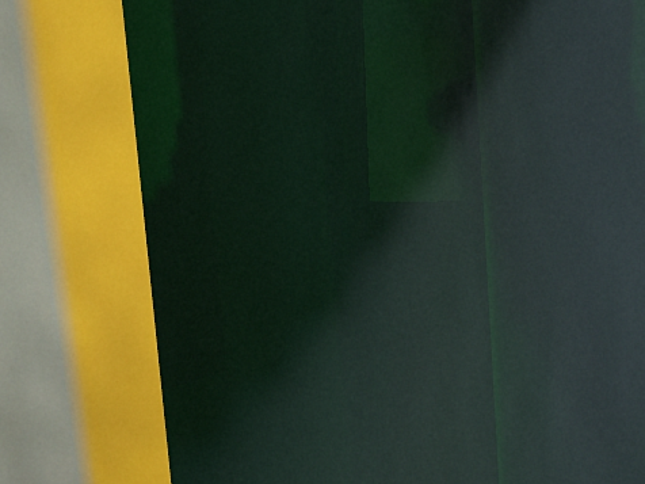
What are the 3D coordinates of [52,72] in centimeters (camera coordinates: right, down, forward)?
(-0.7, -0.4, 3.8)

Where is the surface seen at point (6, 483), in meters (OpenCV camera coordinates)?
(-0.010, 0.008, 0.045)

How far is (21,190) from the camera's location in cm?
4.0

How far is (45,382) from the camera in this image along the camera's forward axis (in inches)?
1.66

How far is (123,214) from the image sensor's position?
0.039 m

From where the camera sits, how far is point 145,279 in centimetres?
3.9

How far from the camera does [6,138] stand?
0.039 m

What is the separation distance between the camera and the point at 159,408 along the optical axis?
0.041 meters

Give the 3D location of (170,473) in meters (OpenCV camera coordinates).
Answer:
(-0.005, 0.007, 0.042)

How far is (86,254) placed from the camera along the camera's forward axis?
0.040 m

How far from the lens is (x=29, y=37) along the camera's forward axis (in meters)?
0.038

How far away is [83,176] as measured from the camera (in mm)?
39
